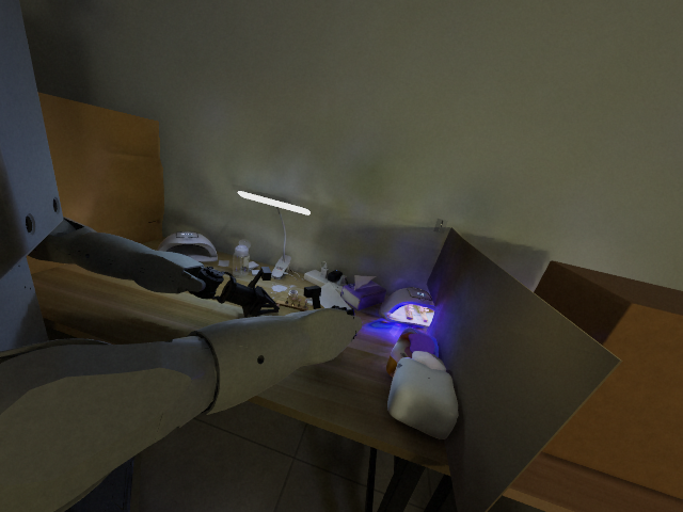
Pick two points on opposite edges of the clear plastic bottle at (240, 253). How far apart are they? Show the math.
Actual size ≈ 15.7 cm
Opposite edges: (239, 277), (242, 239)
Size in the image = √((242 − 239)² + (277 − 239)²) = 38 px
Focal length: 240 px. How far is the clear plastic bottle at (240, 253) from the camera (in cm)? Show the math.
Distance = focal length × actual size / size in the image = 240 × 15.7 / 38 = 99.2 cm
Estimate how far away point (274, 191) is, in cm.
100.6
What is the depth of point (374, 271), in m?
1.039
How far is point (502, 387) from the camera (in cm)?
37.8
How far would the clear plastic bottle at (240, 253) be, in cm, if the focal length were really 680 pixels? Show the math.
Distance = focal length × actual size / size in the image = 680 × 15.7 / 38 = 280.9 cm
